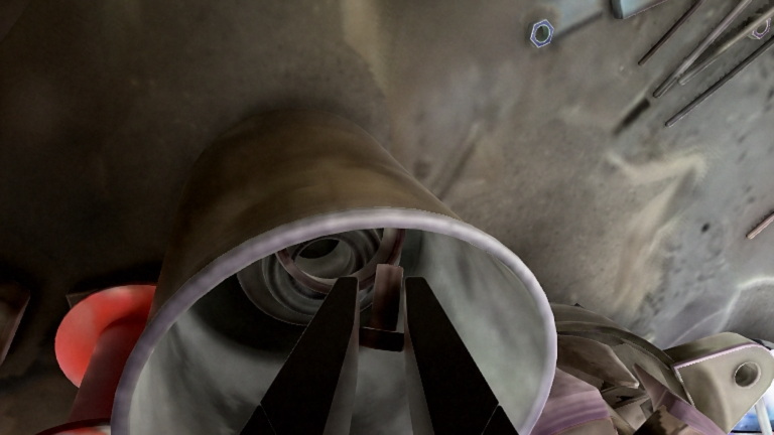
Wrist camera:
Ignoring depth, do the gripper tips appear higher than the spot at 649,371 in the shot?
Yes
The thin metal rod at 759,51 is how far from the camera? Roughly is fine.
21 cm
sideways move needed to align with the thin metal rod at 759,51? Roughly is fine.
16 cm right
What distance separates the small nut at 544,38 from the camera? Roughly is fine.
18 cm
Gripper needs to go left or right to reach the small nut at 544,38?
Right
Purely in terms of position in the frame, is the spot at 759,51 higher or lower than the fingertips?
Higher
